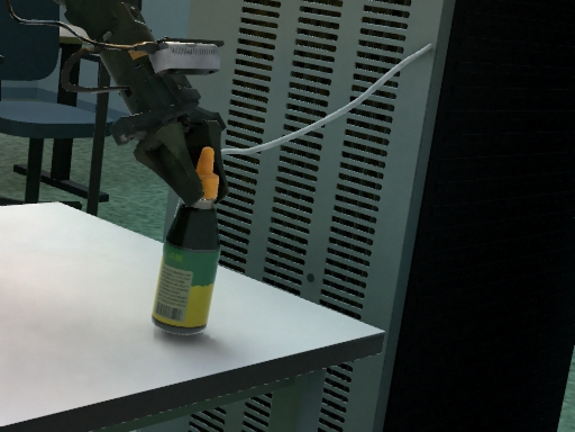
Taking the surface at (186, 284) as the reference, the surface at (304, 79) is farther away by 40.3 cm.
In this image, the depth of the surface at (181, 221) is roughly 104.5 cm.
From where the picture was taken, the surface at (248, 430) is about 156.0 cm away.
